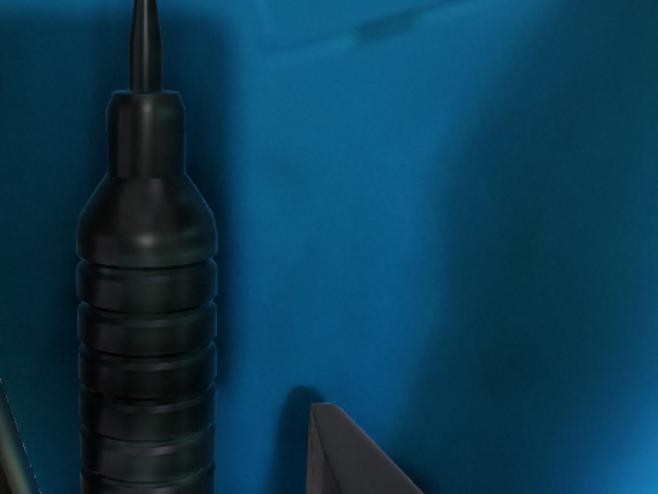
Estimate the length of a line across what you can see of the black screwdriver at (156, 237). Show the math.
Physical size ≈ 1.5 cm
Endpoints: (76, 237), (216, 237)
Apparent size = 216 - 76 = 140 px
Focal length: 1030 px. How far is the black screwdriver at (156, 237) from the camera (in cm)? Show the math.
Distance from the camera = focal length × physical size / apparent size = 1030 × 1.5 / 140 = 11.0 cm
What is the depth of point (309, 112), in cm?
11.7
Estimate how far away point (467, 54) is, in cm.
11.5
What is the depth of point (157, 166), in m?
0.106
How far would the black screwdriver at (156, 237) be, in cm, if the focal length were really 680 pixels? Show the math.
Distance from the camera = focal length × physical size / apparent size = 680 × 1.5 / 140 = 7.3 cm
